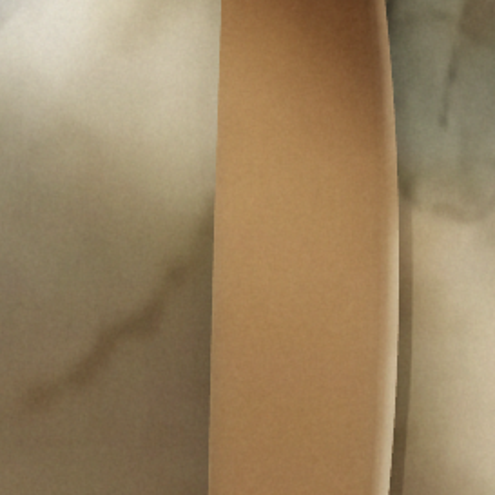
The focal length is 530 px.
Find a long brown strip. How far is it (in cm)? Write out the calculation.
Position in the image: (329, 490)
Endpoints: (212, 325), (398, 329)
Span in pixels = √((398 − 212)² + (329 − 325)²) = 186 px
True span ≈ 2.5 cm
Distance = focal length × true span ÷ span in pixels = 530 × 2.5 ÷ 186 = 7.1 cm
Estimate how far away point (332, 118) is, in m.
0.068
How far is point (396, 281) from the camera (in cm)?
6.8
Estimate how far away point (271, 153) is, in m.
0.069
